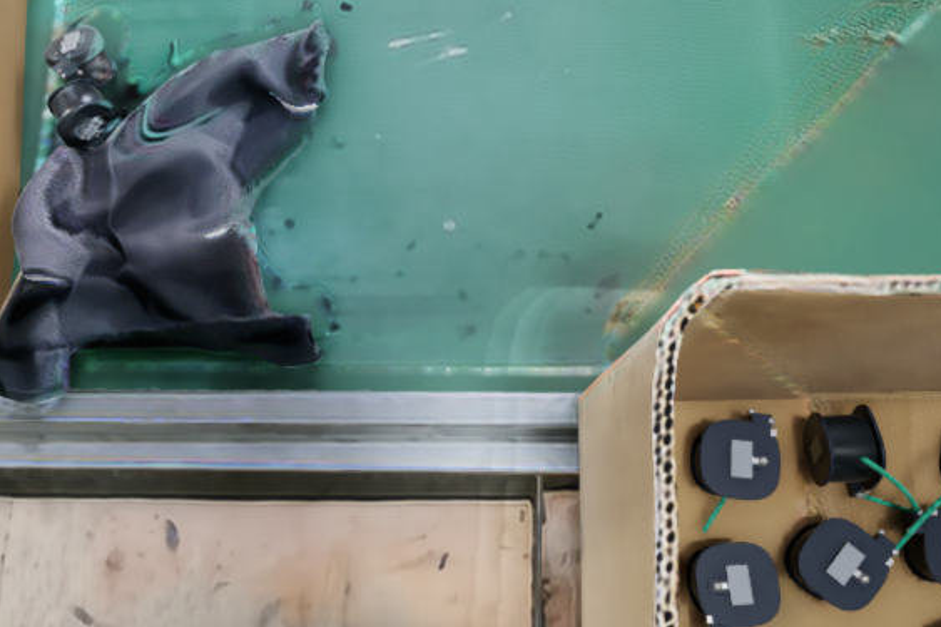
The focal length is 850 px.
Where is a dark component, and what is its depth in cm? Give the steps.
Location: (734, 574)
Edge pixels: (707, 625), (780, 593)
Size in the image = sqrt((780 - 707)^2 + (625 - 593)^2) = 80 px
True size: about 3.4 cm
Depth = focal length * true size / size in the image = 850 * 3.4 / 80 = 36.1 cm
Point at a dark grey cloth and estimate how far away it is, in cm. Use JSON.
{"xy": [179, 199], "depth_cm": 45.5}
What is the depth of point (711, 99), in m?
0.50
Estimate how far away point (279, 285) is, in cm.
47.8
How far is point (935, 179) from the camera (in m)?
0.48
